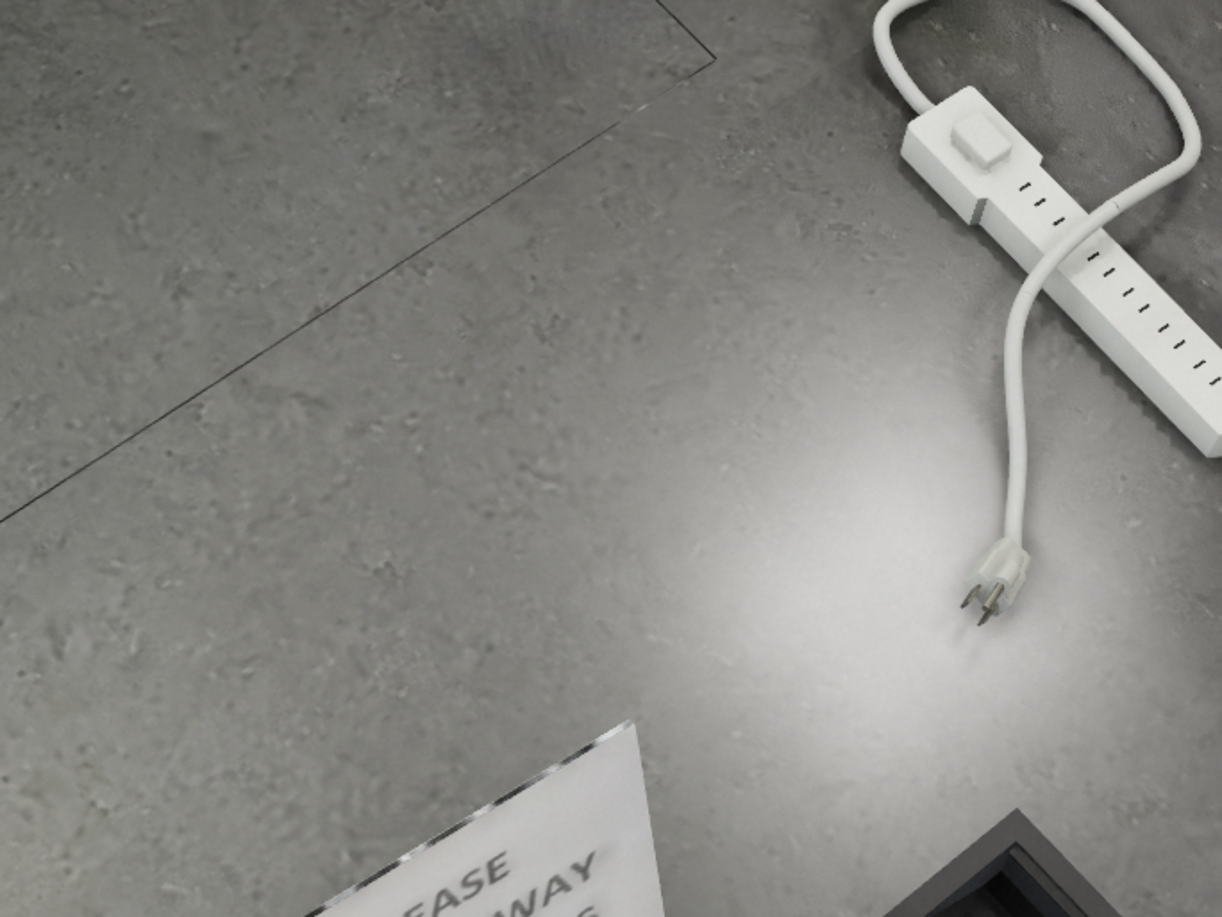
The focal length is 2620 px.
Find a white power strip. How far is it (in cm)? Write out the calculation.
Pixel: (1176, 378)
Edges: (1129, 377), (1189, 318)
Size in pixels = √((1189 - 1129)² + (377 - 318)²) = 84 px
True size ≈ 4.4 cm
Depth = focal length × true size / size in pixels = 2620 × 4.4 / 84 = 137.2 cm
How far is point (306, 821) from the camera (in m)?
1.279
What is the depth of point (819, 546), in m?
1.358
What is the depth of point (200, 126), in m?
1.451
